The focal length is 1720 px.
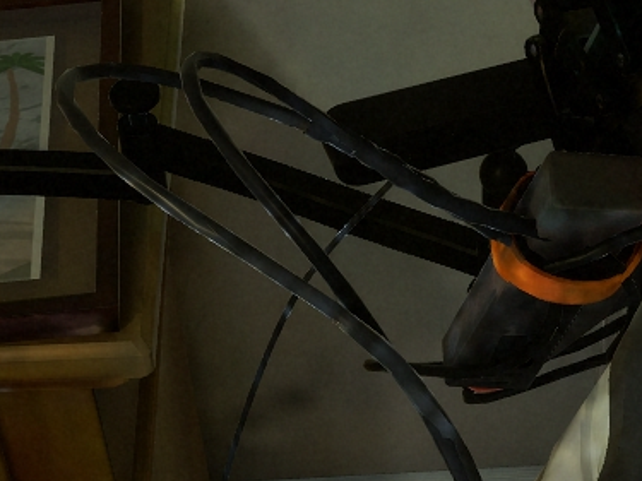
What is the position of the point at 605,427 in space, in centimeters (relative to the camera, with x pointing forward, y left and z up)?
(48.3, -8.0, -5.3)

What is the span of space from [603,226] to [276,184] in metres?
0.402

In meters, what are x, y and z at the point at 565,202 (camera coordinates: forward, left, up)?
(0.558, -0.079, 0.012)

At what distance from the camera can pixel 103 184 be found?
1019 mm

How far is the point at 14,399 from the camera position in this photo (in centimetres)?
129.8

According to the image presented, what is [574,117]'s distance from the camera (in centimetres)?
71.7

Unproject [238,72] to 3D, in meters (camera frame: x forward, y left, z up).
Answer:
(0.539, 0.026, 0.053)

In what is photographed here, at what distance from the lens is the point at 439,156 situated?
82.0cm

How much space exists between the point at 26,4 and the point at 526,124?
0.744 metres

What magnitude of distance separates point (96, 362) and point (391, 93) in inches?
18.28

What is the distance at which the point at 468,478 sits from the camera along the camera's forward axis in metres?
0.458

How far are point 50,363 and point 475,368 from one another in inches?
24.72

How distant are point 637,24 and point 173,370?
3.836 feet

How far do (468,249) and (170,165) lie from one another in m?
0.192

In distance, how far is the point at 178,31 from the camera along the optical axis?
147.8 cm

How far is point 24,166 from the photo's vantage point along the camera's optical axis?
1.021 metres

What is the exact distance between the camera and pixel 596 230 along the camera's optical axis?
1.871ft

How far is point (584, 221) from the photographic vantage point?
56.5 cm
